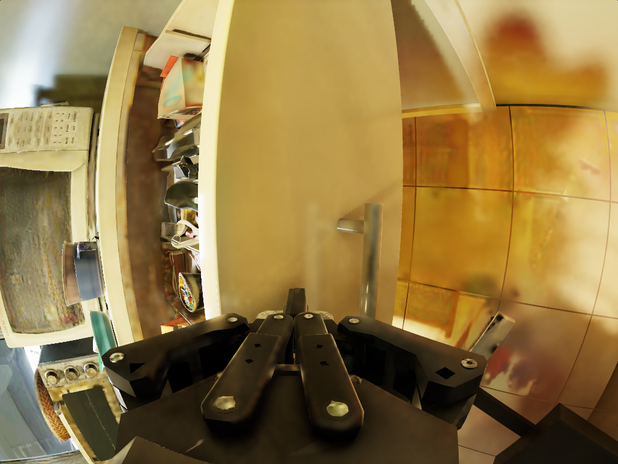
How long is a straight line from the fingertips to the spot at (79, 284), in m? A rough figure will do.
Answer: 0.41
how far ahead of the gripper tips is the spot at (193, 190) along its axis
Give it in m. A rough figure will do.
Answer: 0.28
What forward distance along the gripper's axis separates the fingertips from the spot at (386, 228), in m? A rough figure will do.
Answer: 0.09
Left or right: where is the spot at (386, 228) relative to the jaws?
Answer: right
What planar nudge makes the fingers point straight at the spot at (193, 190), in m? A rough figure will do.
Answer: 0.19 left, 0.08 up
